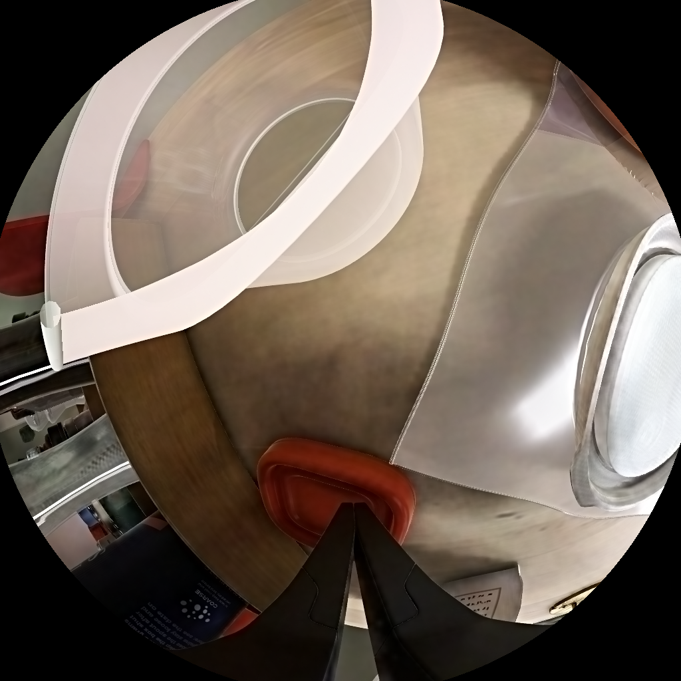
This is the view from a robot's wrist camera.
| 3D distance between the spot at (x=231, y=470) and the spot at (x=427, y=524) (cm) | 9.5 |
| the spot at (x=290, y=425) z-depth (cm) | 9.1 |
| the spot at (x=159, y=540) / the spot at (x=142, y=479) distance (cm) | 5.2 |
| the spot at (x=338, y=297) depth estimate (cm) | 7.3 |
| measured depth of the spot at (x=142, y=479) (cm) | 6.3 |
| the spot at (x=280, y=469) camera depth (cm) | 9.1 |
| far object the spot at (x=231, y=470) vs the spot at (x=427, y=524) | spot at (x=231, y=470) |
